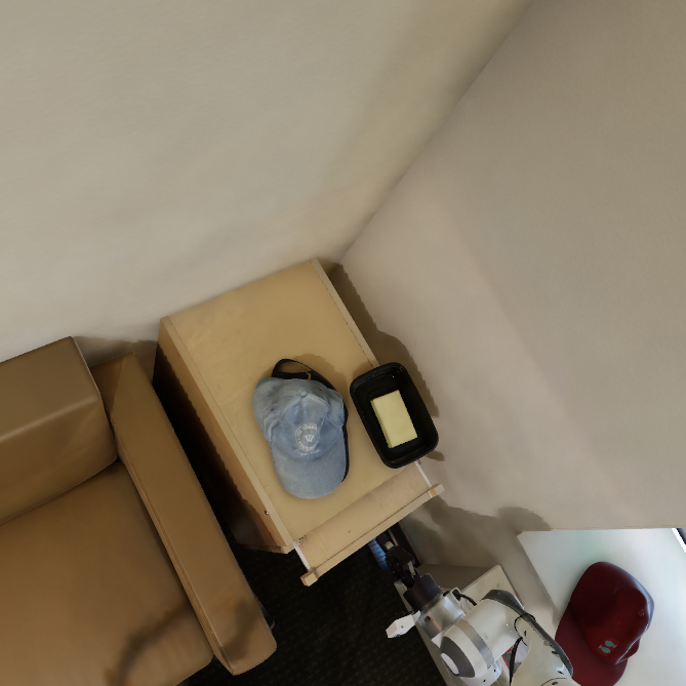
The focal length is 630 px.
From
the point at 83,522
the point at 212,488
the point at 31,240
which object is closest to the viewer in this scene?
the point at 31,240

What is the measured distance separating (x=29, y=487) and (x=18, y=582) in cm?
25.8

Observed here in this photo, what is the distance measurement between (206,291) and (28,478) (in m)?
0.51

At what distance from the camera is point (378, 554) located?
205.7 centimetres

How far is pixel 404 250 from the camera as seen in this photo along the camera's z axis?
4.554 ft

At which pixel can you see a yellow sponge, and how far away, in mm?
(393, 403), 1442 mm

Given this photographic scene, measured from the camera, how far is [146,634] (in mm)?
1422

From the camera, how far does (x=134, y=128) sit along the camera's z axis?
684 millimetres

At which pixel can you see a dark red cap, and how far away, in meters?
(608,617), 1.338 meters

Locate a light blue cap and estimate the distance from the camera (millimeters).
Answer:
[303,461], 1316 millimeters

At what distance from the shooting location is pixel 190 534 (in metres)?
1.29

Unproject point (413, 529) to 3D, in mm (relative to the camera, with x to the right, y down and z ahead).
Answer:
(220, 582, 1974)

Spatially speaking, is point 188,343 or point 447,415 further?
point 447,415

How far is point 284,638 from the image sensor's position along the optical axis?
1.95 m

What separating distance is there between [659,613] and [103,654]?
1272mm

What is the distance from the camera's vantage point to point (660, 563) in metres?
1.52

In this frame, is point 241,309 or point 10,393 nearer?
point 10,393

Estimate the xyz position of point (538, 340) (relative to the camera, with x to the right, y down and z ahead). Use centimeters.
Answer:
(35.0, -0.4, 113.4)

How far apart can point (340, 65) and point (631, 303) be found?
533 millimetres

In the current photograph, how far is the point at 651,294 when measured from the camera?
2.936 feet
